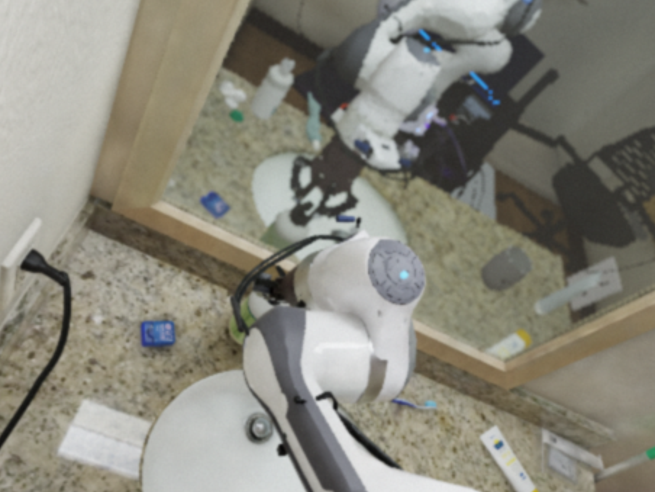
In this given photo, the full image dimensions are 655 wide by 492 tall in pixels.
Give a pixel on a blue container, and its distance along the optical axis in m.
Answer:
(163,330), 0.881 m

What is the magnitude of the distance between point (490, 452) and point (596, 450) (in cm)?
37.7

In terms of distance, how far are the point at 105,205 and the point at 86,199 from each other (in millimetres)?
29

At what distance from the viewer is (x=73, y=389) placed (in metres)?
0.79

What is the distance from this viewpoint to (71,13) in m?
0.41

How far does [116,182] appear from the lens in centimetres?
83.7

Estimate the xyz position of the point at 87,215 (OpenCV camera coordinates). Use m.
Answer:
(-0.381, -0.049, 0.853)

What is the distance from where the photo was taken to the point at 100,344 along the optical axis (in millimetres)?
841

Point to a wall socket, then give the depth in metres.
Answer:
(10,276), 0.604 metres

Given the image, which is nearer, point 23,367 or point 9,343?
point 9,343

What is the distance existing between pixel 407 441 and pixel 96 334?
0.59 metres

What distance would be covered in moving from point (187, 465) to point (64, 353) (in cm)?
29.9

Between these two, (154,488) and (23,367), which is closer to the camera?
(23,367)

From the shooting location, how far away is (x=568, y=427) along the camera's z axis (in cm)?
117.6

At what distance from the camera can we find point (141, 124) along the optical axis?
0.71 metres

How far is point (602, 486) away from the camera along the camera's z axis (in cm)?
145.7

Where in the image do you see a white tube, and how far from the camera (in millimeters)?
[503, 449], 1103 millimeters

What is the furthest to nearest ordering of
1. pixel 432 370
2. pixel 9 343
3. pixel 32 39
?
pixel 432 370
pixel 9 343
pixel 32 39

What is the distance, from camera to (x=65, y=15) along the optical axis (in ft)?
1.32

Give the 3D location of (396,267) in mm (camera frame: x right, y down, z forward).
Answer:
(69, 21, 536)

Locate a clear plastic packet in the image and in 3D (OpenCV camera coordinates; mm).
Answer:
(552, 462), at (484, 462, 1161)
